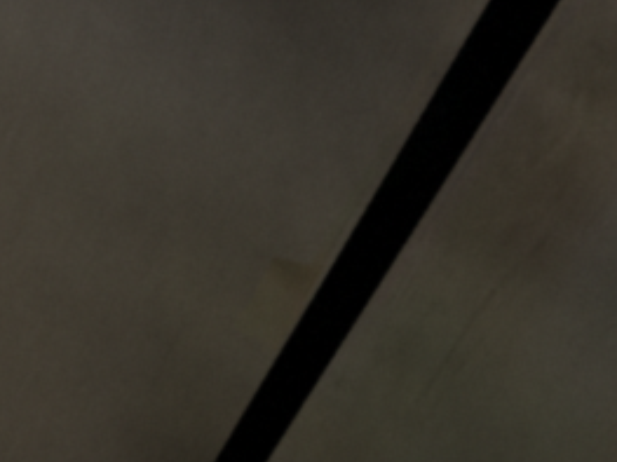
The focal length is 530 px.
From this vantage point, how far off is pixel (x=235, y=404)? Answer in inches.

6.7 in

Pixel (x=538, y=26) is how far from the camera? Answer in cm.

17.2 cm

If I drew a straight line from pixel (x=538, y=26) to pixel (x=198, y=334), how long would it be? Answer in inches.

5.3 in

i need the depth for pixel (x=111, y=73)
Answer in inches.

6.1 in

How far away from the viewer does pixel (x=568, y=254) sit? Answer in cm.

18.1 cm

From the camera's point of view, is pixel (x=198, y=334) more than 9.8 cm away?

yes

